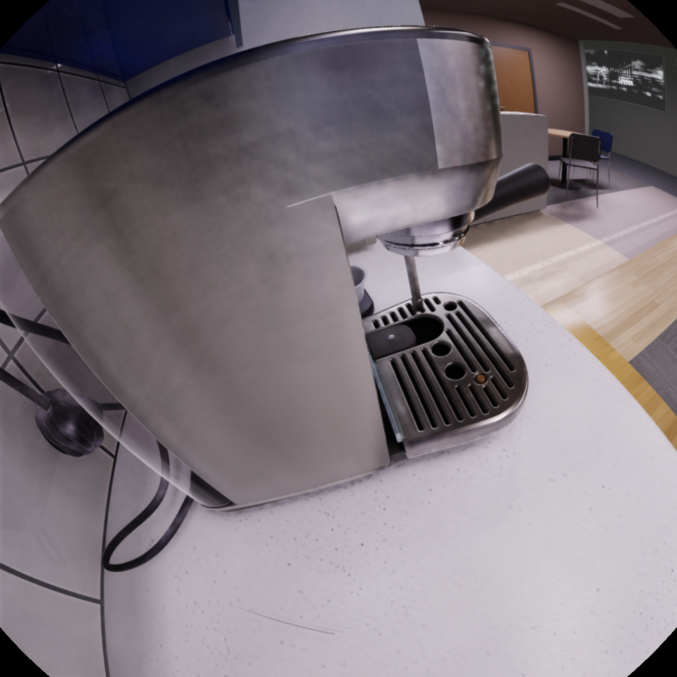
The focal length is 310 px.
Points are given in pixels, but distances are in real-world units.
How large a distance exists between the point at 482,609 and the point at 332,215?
273 mm

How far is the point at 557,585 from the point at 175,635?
329 millimetres

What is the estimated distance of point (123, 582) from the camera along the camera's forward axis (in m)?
0.20

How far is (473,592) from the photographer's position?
159 millimetres

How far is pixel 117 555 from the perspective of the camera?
21.9 cm

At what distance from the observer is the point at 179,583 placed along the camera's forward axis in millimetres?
199

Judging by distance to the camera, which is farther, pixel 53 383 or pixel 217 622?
pixel 53 383

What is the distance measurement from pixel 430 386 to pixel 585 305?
184.4 cm

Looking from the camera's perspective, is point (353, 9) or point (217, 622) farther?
point (353, 9)

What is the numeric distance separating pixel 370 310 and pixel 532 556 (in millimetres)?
346

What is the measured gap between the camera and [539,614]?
12.6 centimetres

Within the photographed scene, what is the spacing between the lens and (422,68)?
0.250ft

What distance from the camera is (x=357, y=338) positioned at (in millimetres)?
145

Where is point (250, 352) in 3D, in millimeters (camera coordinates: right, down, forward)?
(-40, 6, 136)

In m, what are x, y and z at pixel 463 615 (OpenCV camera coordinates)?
(0.093, 0.205, 0.148)

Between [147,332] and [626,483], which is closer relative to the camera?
[147,332]

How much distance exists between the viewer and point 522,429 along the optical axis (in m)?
0.25
